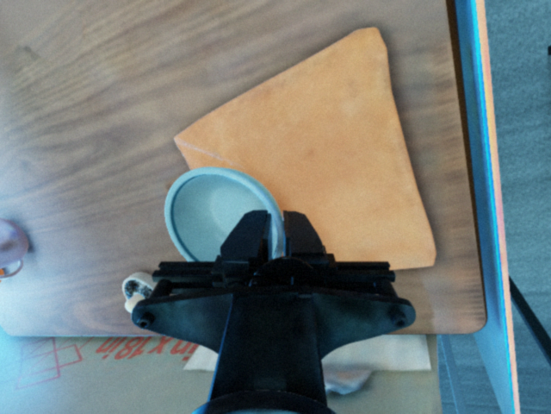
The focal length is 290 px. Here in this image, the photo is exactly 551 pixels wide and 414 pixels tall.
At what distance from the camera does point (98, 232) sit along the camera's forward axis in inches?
11.51

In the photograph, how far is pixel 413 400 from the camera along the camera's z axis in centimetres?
17.4

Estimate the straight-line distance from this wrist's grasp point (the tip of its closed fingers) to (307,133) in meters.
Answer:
0.063

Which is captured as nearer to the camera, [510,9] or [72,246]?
[72,246]

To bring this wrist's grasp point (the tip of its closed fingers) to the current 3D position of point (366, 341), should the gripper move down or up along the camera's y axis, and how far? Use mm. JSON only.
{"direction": "down", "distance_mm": 95}

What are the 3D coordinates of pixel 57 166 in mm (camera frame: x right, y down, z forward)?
(-205, -38, 276)

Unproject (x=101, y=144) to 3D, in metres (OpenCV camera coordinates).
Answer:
(-0.147, -0.053, 0.247)

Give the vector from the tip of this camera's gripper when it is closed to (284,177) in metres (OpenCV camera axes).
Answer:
(0.005, -0.032, 0.034)

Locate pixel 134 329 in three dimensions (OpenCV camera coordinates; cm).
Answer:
(-16.3, 14.3, 33.8)

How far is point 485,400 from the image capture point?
3.387ft

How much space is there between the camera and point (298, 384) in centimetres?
6.8

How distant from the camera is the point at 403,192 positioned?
6.72 inches

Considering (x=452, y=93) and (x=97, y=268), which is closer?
(x=452, y=93)

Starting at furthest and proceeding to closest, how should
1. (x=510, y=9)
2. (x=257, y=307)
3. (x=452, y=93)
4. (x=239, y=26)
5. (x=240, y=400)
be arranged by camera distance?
(x=510, y=9)
(x=239, y=26)
(x=452, y=93)
(x=257, y=307)
(x=240, y=400)

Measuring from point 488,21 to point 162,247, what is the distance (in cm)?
84.8

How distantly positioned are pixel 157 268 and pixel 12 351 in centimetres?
32.3

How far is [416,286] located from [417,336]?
45mm

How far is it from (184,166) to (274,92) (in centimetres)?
9.6

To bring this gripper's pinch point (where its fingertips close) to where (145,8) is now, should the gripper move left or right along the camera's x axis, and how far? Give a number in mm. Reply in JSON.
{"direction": "left", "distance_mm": 86}

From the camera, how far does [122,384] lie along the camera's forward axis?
0.908 feet

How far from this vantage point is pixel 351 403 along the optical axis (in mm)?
186

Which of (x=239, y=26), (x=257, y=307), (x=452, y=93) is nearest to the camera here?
(x=257, y=307)

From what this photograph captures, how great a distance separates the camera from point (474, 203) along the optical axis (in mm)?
167

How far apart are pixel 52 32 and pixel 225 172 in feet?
0.656

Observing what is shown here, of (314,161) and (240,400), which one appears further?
(314,161)

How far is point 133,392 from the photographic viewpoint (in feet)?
0.858

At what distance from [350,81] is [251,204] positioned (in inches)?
3.52
